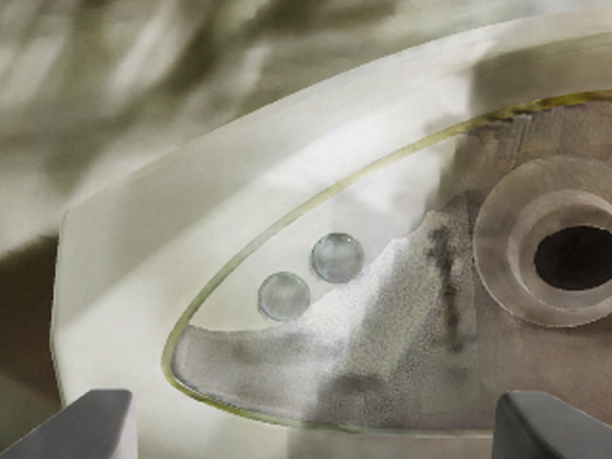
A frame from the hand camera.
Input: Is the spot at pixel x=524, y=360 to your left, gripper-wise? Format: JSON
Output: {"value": false}
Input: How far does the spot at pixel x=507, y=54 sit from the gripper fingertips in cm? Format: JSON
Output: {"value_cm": 37.1}
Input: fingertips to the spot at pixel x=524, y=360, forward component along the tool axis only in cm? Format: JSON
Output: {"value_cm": 34.3}
